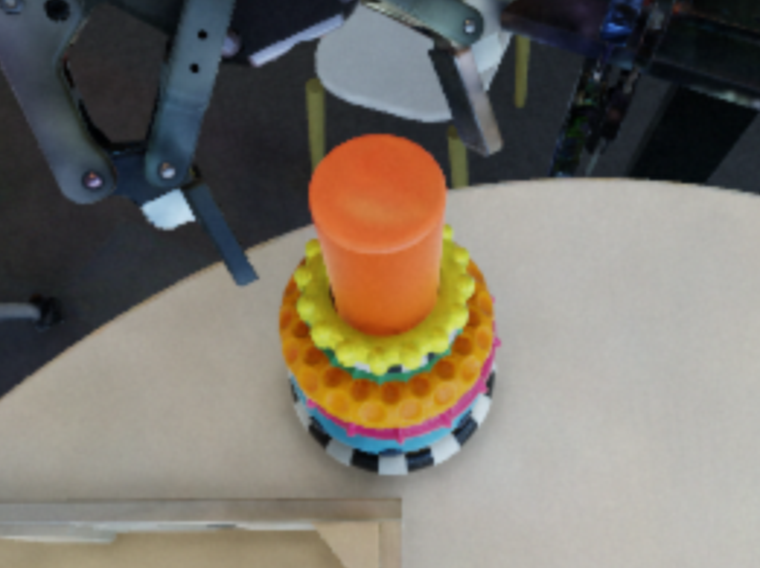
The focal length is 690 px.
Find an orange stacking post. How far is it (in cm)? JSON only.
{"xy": [374, 219], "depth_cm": 19.0}
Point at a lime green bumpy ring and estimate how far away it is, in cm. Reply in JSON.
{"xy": [455, 254], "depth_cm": 25.5}
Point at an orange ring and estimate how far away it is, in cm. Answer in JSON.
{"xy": [336, 385], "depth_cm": 26.1}
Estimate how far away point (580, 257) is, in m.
0.397
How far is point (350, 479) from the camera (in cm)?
33.9
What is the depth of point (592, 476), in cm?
34.1
